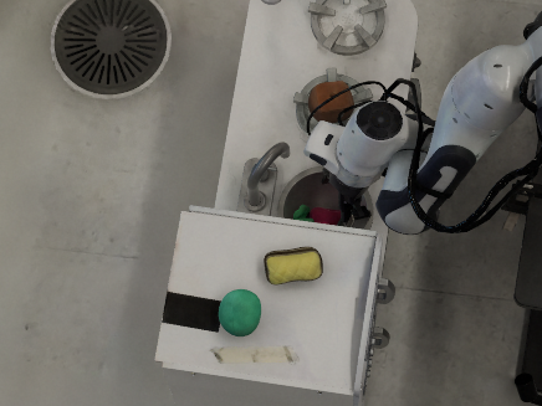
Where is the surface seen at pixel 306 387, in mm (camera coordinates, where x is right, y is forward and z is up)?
(53, 3126, -276)

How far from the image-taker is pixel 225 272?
3.181 m

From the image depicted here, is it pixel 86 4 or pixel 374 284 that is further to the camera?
pixel 86 4

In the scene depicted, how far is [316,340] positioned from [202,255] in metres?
0.219

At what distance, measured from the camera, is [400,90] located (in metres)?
3.656

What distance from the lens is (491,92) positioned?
9.807 ft

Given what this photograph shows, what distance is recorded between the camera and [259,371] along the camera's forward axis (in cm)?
313.6

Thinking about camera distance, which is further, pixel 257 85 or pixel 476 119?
pixel 257 85

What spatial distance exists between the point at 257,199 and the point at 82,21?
31.75 inches

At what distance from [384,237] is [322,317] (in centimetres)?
45.6

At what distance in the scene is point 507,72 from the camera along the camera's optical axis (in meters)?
2.981

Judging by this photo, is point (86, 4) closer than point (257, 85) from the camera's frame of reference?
No

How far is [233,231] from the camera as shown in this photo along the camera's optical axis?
3.198 metres

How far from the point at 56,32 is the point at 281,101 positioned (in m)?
0.706

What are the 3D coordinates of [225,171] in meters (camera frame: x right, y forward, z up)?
(-0.079, 3.623, 0.054)

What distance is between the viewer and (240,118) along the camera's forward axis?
3.649 m

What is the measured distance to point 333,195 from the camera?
3657 millimetres
